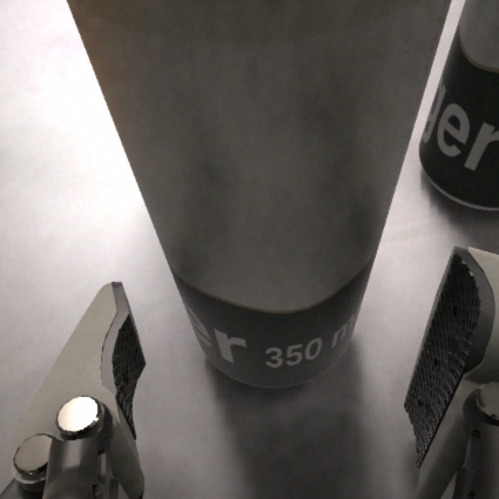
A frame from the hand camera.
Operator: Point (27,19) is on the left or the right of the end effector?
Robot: left
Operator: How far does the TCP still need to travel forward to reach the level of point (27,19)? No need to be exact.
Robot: 0.23 meters
